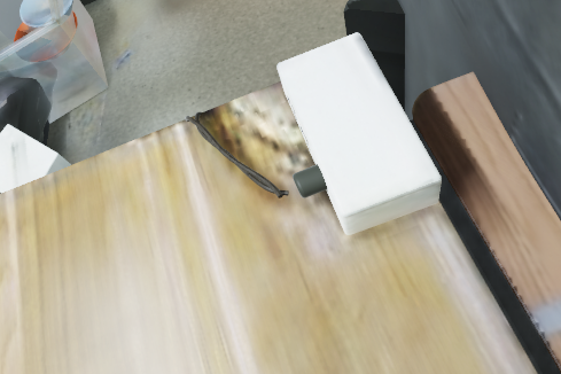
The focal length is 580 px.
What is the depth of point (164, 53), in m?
1.724
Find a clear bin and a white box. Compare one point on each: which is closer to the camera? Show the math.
Clear bin: at (54, 29), depth ~ 146.4 cm
White box: at (326, 111), depth ~ 43.6 cm
Comparison: 43.6 < 146.4
Closer to the camera: white box
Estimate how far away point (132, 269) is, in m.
0.467
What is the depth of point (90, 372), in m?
0.435
